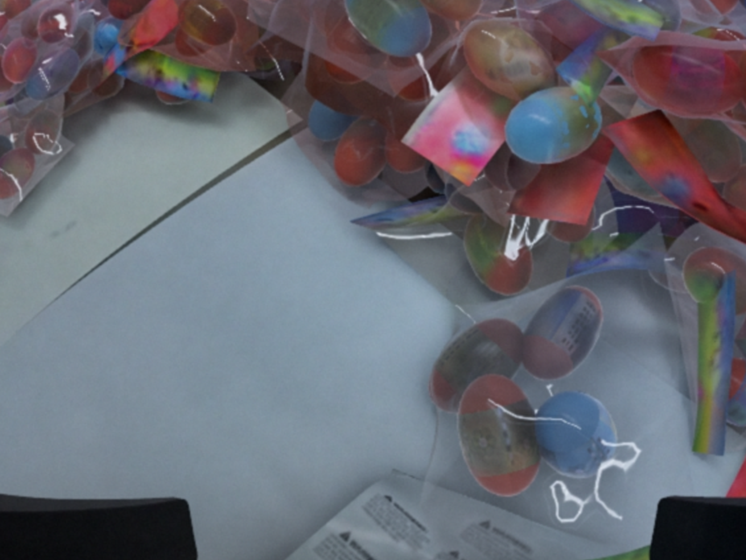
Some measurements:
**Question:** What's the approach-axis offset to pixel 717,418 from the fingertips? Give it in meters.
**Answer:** 0.098 m

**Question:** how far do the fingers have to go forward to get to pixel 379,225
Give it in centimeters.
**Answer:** 15.8 cm

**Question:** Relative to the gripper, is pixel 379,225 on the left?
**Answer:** yes

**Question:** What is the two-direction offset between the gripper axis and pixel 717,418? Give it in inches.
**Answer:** right 4.9 in, down 0.7 in

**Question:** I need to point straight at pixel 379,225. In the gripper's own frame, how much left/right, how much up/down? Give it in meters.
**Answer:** left 0.020 m, up 0.069 m

